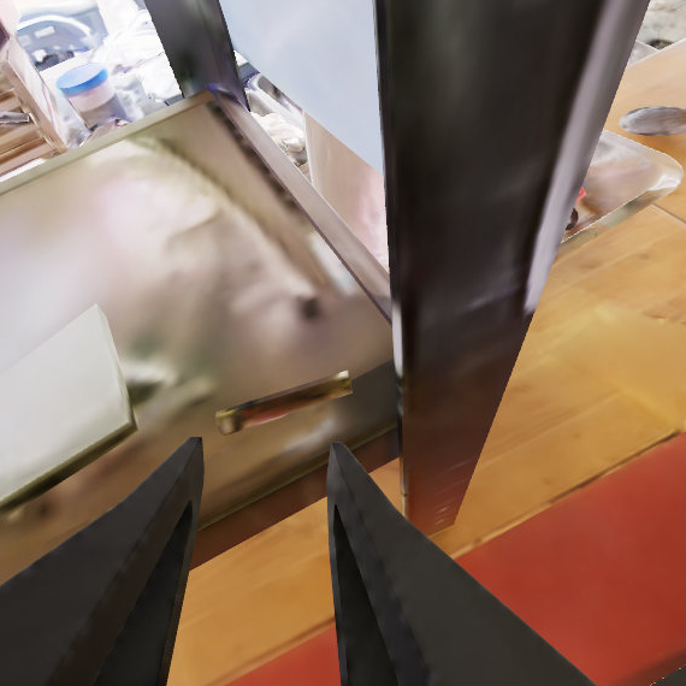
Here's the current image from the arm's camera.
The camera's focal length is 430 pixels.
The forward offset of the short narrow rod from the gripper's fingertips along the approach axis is 3.8cm.
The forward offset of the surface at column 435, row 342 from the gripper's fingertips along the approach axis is 1.3cm.
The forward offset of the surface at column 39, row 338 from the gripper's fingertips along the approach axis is 10.2cm.
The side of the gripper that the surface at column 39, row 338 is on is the left.
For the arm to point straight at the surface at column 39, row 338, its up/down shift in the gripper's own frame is 2.2cm down.
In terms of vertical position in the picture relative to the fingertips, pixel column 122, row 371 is further up.
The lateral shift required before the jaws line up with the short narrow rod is 1.0cm to the left.
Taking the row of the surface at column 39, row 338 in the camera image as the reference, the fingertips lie below it.
